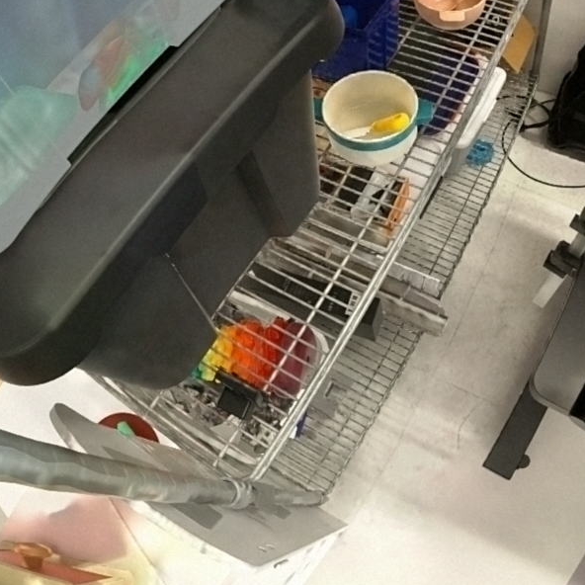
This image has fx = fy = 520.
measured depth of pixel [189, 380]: 1101 mm
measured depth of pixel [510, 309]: 1275 mm
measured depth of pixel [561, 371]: 472 mm
